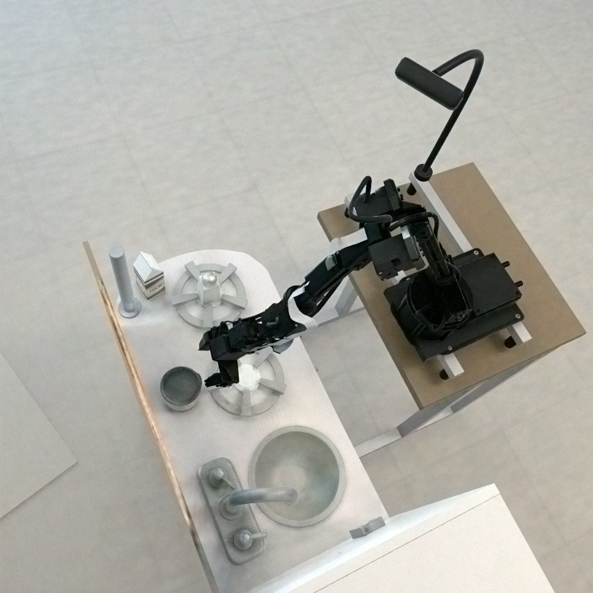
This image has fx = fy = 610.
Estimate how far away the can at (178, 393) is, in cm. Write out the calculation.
Real size ≈ 8.0 cm
Edge pixels: (174, 411), (185, 366)
Size in the image = √((185 − 174)² + (411 − 366)²) = 46 px
Distance from the camera = focal length × real size ÷ size in the image = 610 × 8.0 ÷ 46 = 106.1 cm
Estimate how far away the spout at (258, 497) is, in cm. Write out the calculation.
Real size ≈ 10.1 cm
Edge pixels: (227, 502), (298, 493)
Size in the image = √((298 − 227)² + (502 − 493)²) = 72 px
Distance from the camera = focal length × real size ÷ size in the image = 610 × 10.1 ÷ 72 = 85.6 cm
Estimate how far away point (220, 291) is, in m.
1.109
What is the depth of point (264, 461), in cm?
103.7
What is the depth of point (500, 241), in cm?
115.2
